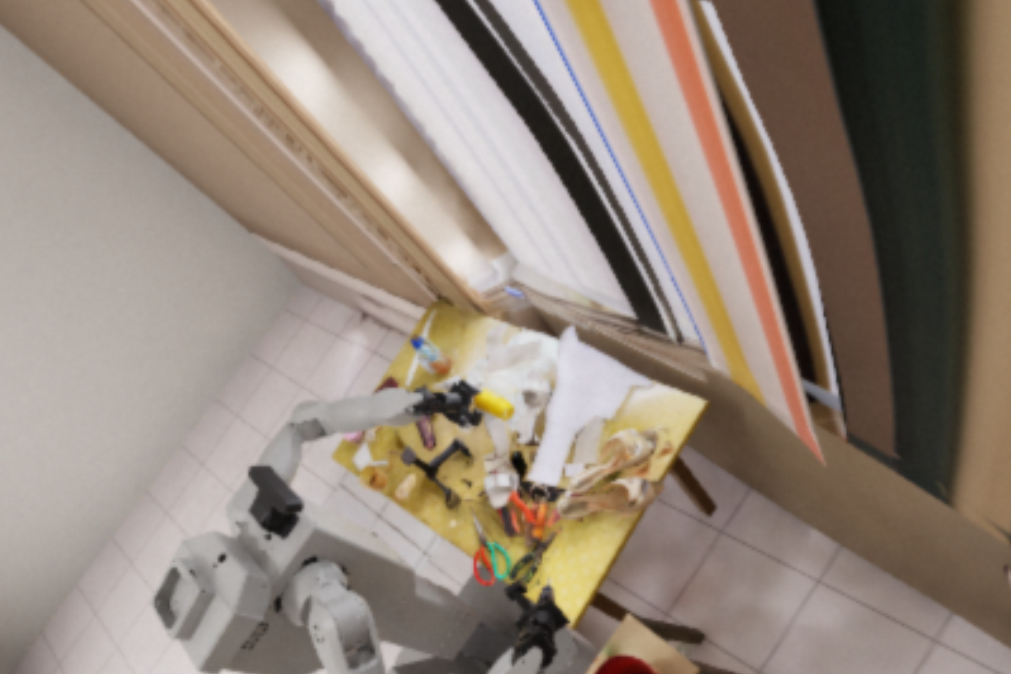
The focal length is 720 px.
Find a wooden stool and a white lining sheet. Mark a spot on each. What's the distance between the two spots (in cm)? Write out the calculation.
Wooden stool: pixel (677, 667), depth ~ 190.7 cm
White lining sheet: pixel (601, 383), depth ~ 206.0 cm
Offset across the image ~ 77.2 cm
Depth offset = 206.0 - 190.7 = 15.3 cm
Total distance = sqrt(offset across the image**2 + depth offset**2) = sqrt(77.2**2 + 15.3**2) = 78.7 cm
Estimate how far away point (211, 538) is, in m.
1.626
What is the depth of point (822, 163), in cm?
83.2
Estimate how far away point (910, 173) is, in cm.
72.8
